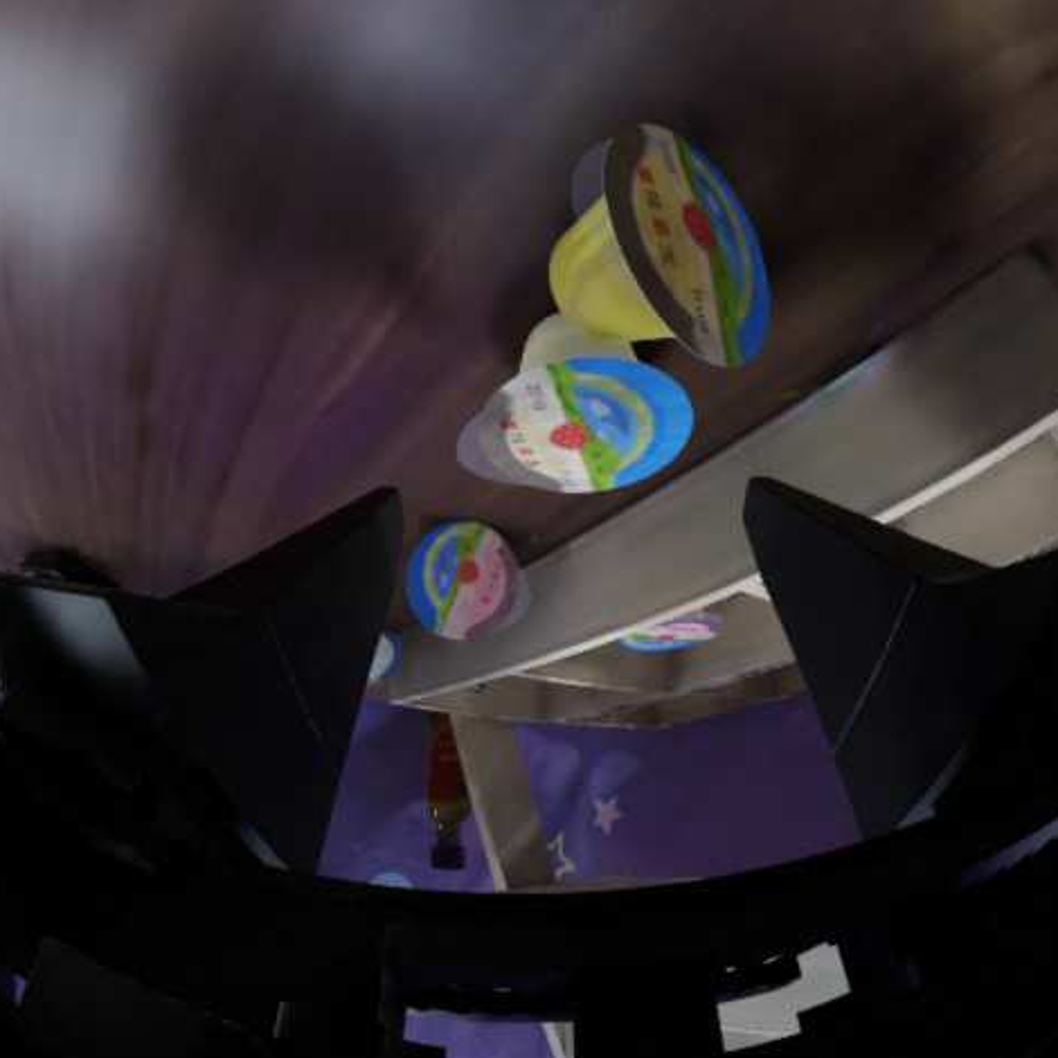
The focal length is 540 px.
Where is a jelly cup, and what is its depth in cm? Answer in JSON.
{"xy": [597, 408], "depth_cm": 11.5}
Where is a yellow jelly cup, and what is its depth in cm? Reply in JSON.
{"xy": [624, 241], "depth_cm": 7.7}
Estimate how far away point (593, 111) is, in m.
0.091
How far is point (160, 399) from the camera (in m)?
0.156
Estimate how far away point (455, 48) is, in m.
0.080
